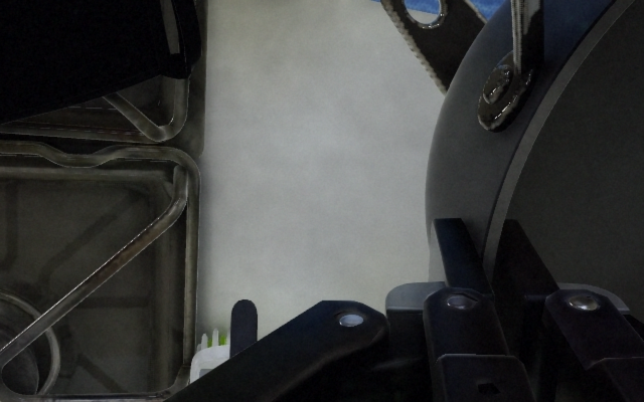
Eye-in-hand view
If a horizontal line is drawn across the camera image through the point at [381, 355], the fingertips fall above it.
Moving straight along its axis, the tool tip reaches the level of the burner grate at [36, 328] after 144 millimetres.
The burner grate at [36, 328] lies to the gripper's left.
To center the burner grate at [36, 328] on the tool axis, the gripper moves 166 millimetres to the left and 104 millimetres down.
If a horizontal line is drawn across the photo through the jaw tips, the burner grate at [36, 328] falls below it.
